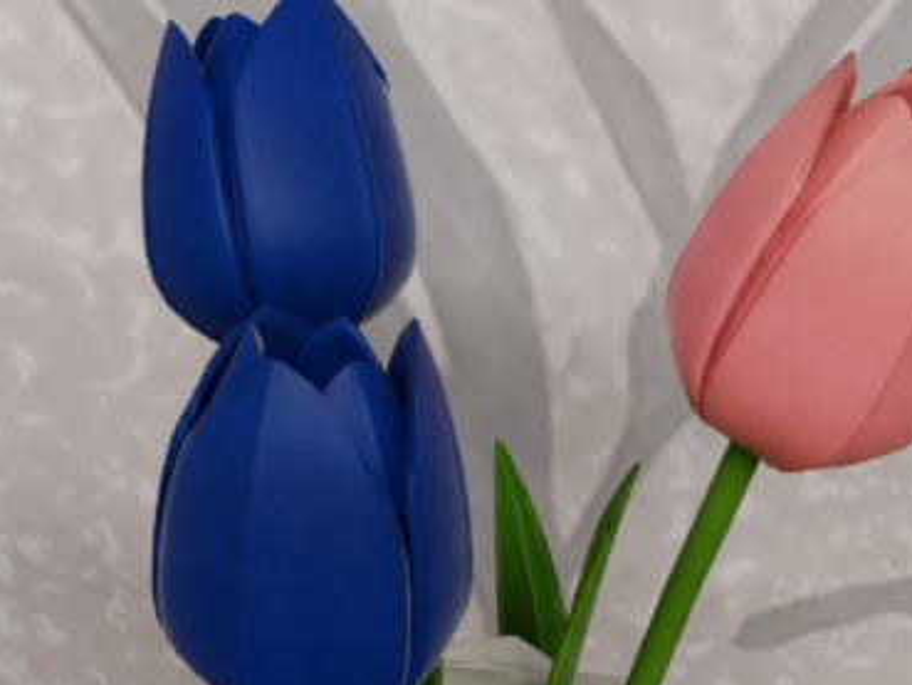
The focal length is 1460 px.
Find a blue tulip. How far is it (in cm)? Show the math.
Position in the image: (255, 114)
Edges: (141, 185), (404, 152)
Span in the image = √((404 - 141)² + (185 - 152)²) = 265 px
Physical span ≈ 3.3 cm
Distance = focal length × physical span / span in the image = 1460 × 3.3 / 265 = 18.2 cm
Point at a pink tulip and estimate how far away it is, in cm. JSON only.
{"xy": [863, 248], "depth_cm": 14.9}
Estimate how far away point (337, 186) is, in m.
0.173
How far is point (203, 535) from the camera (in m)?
0.144
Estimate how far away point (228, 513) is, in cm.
14.1
